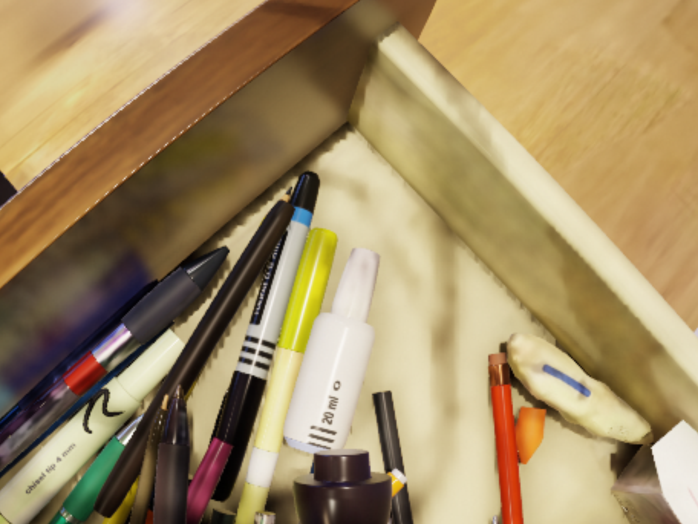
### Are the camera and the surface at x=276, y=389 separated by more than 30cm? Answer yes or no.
no

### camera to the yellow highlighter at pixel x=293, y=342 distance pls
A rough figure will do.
Around 25cm.

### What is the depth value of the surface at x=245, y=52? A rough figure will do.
It's 17cm away.

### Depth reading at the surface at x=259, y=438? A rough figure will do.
I'd estimate 25cm.

